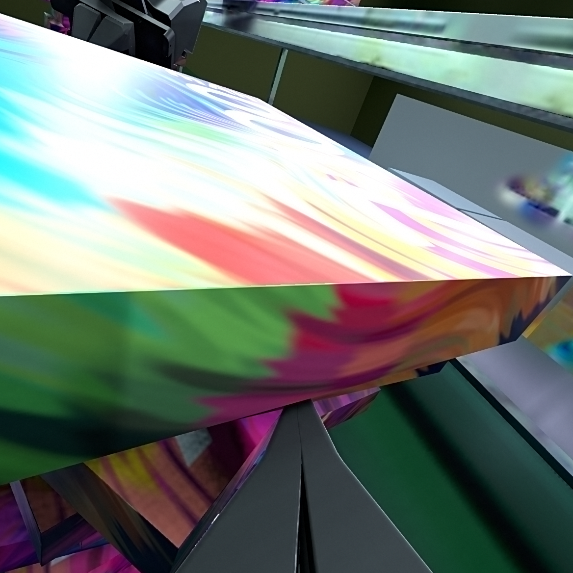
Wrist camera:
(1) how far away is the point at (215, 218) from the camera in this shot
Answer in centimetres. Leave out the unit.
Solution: 7.2
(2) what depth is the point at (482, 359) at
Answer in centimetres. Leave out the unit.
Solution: 82.3
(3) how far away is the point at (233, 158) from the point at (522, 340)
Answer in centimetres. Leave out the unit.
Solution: 111.4
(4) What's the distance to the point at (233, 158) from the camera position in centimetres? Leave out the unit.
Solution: 11.7
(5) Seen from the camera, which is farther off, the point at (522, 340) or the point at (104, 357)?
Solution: point at (522, 340)
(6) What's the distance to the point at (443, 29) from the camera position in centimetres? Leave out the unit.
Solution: 34.7
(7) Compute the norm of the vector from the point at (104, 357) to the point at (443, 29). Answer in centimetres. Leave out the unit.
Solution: 43.1
